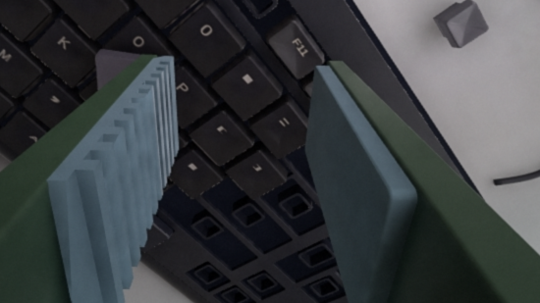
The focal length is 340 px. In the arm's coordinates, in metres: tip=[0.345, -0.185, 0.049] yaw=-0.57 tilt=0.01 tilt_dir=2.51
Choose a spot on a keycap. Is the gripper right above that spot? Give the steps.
Keycap: at (462, 15)
Where the gripper would land: (243, 72)
Gap right in the picture ≈ 0.071 m
Gap up in the picture ≈ 0.017 m
Picture right, in the arm's axes = (cos(yaw), sin(yaw)) = (cos(-0.57), sin(-0.57)) = (0.842, -0.540)
Picture up, in the arm's axes = (-sin(yaw), cos(yaw)) = (0.540, 0.842)
Move = gap right × picture right + gap up × picture up = 0.071 × (0.842, -0.540) + 0.017 × (0.540, 0.842) = (0.069, -0.024) m
Target = tip + move = (0.345, -0.185) + (0.069, -0.024) = (0.414, -0.209) m
Length of the move = √(0.069² + (-0.024)²) = 0.073 m
Lined up (within 0.02 m)? 0.073 ≥ 0.02, so no
